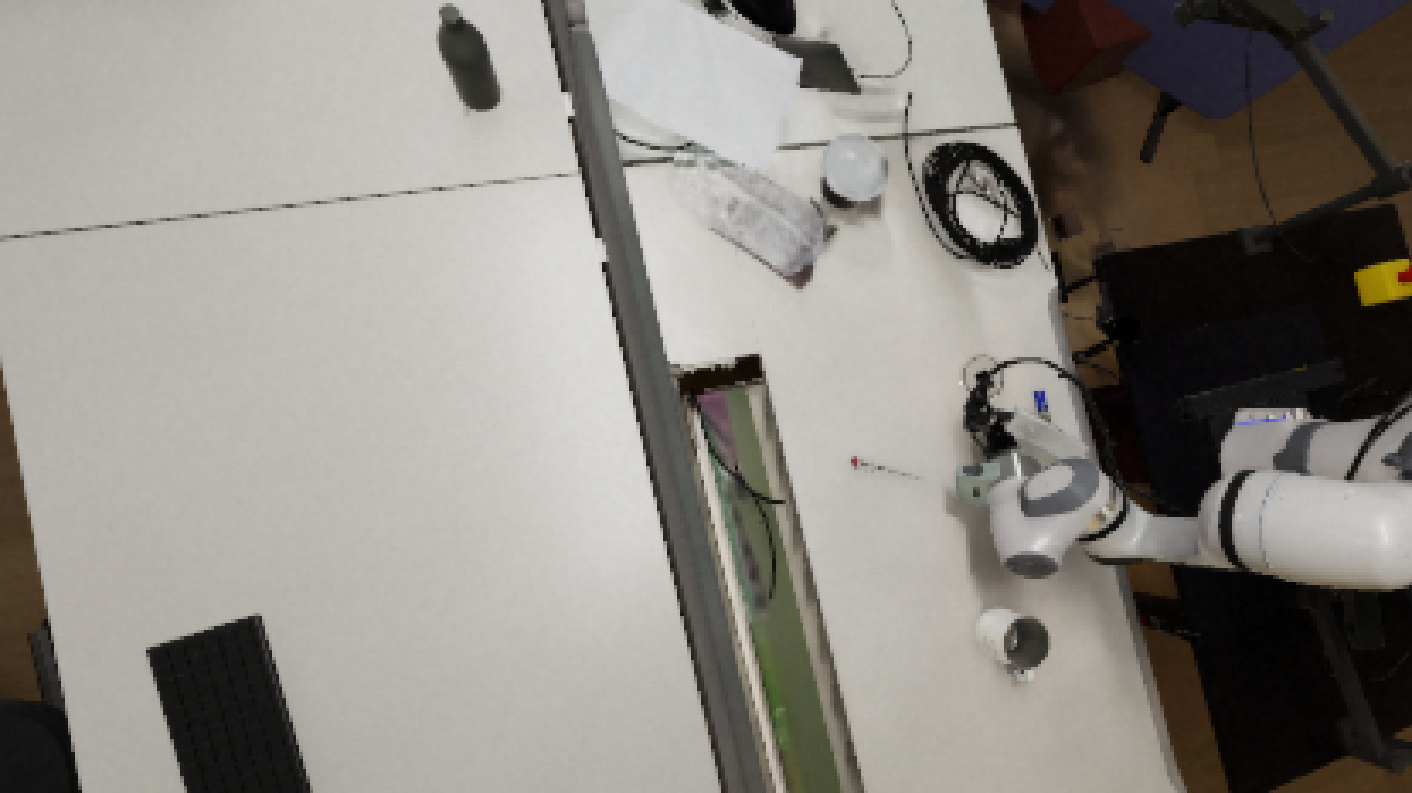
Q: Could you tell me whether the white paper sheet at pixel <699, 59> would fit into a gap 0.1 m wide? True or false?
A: False.
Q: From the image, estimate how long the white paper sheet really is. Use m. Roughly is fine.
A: 0.33
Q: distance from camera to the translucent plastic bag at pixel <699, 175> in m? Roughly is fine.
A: 1.11
